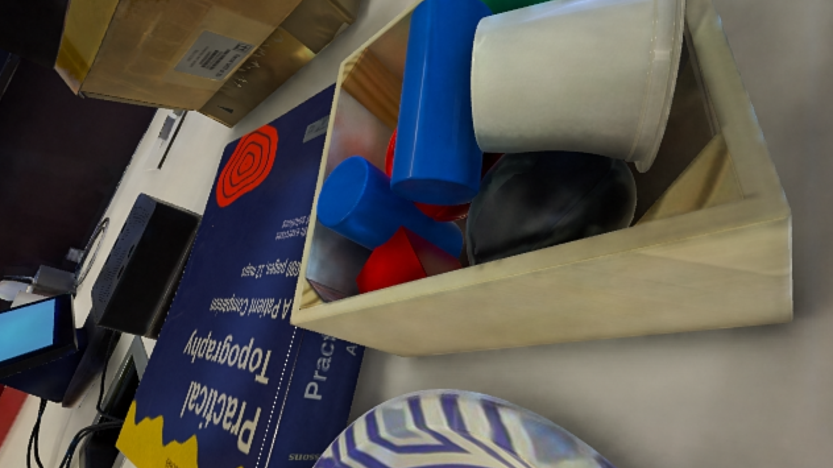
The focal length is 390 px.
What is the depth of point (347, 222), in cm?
14.0
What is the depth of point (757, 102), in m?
0.121
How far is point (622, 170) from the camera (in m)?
0.108
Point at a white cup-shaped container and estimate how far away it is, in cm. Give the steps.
Position in the image: (585, 66)
Edge pixels: (474, 39), (678, 66)
Size in the image = √((678 - 474)² + (66 - 39)²) = 206 px
True size ≈ 4.7 cm
Depth = focal length × true size / size in the image = 390 × 4.7 / 206 = 8.9 cm
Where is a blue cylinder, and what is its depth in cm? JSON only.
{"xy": [356, 216], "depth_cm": 13.9}
